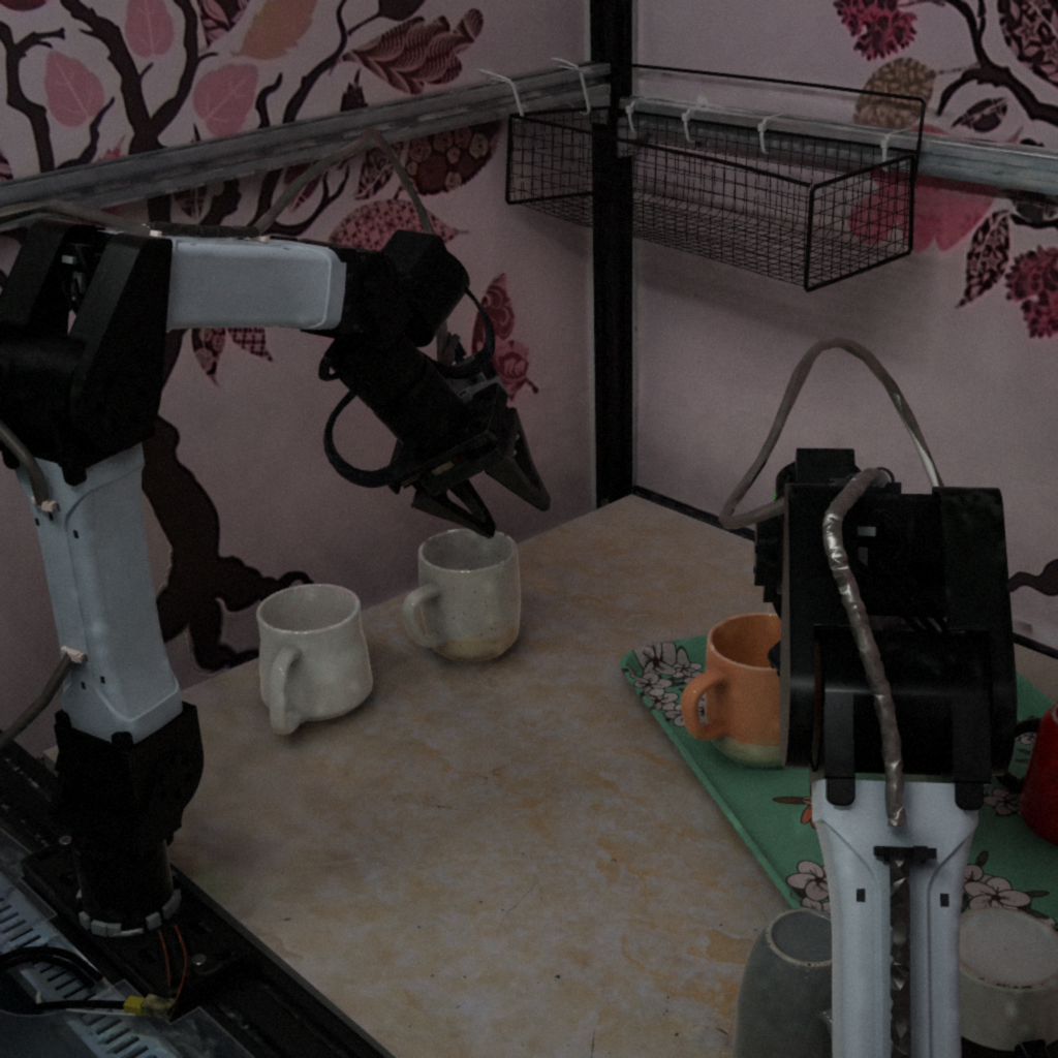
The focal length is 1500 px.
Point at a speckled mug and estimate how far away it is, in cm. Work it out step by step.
Location: (479, 580)
Edge pixels: (461, 528), (461, 662)
Span in pixels = 662 - 528 = 134 px
True span ≈ 12.3 cm
Distance from the camera = focal length × true span / span in pixels = 1500 × 12.3 / 134 = 137.7 cm
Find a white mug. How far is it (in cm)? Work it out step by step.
Location: (307, 647)
Edge pixels: (300, 584), (322, 719)
Span in pixels = √((322 - 300)² + (719 - 584)²) = 137 px
True span ≈ 12.1 cm
Distance from the camera = focal length × true span / span in pixels = 1500 × 12.1 / 137 = 132.5 cm
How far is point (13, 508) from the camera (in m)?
1.229
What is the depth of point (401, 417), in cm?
111.1
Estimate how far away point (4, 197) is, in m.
1.102
